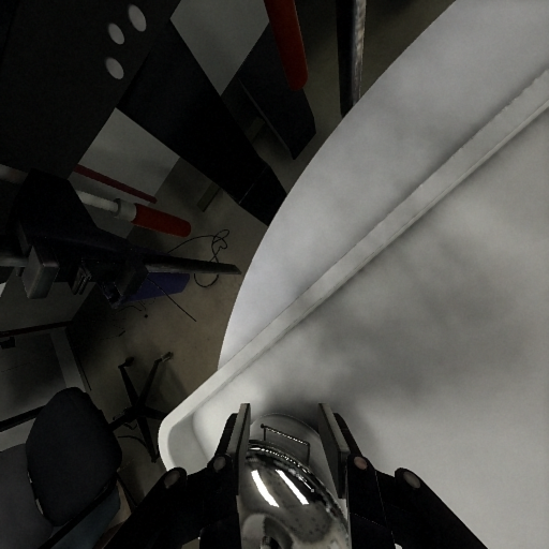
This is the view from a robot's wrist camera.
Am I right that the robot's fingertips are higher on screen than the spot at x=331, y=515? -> Yes.
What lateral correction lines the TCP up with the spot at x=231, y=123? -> Left by 54 millimeters.
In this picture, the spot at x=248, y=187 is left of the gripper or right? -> Left.
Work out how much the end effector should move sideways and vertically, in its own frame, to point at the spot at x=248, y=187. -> Left by 48 millimeters and up by 247 millimeters.
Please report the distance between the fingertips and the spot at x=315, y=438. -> 33 millimeters.
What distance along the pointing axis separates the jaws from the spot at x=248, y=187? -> 125 millimeters.
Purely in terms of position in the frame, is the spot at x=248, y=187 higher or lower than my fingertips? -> Higher.
